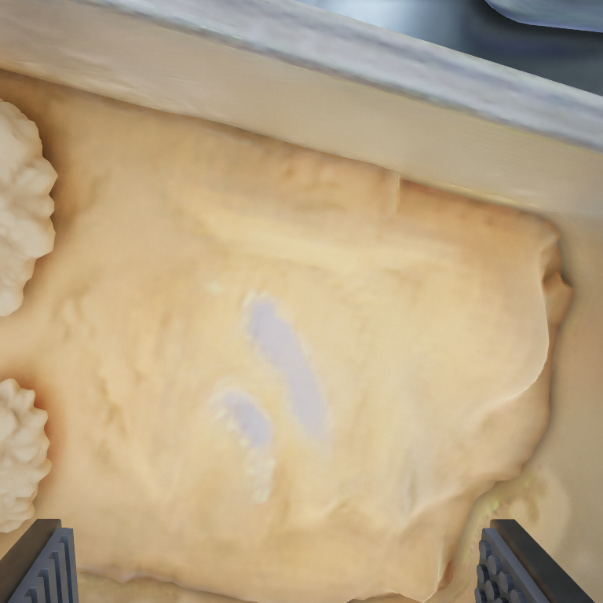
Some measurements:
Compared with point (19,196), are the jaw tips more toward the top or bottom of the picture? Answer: The jaw tips are nearer the bottom of the picture than point (19,196).
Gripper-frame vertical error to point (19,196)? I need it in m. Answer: The up/down offset of point (19,196) from the tool axis, in the gripper frame, is 0.078m up.
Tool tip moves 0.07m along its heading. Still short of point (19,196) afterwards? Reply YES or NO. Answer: YES
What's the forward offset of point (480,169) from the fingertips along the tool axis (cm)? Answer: Around 10.1cm forward.
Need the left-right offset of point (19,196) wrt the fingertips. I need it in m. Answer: Close to 0.106m left.
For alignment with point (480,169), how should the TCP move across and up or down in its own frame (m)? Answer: It's 0.083m right and 0.088m up in the gripper's frame.
